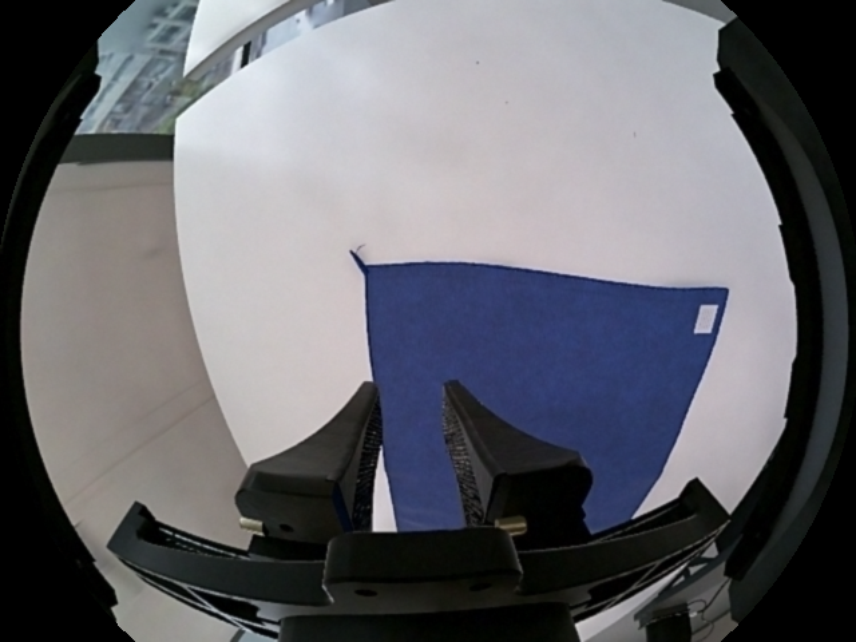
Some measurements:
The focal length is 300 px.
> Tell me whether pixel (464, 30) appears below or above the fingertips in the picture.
above
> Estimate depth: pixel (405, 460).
271 mm
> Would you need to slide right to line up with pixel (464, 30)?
yes
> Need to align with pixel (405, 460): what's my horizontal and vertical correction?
7 mm to the left, 147 mm down
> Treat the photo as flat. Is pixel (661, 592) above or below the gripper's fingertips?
below
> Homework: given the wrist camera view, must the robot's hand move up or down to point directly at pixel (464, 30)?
up
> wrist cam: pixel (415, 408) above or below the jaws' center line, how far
80 mm down
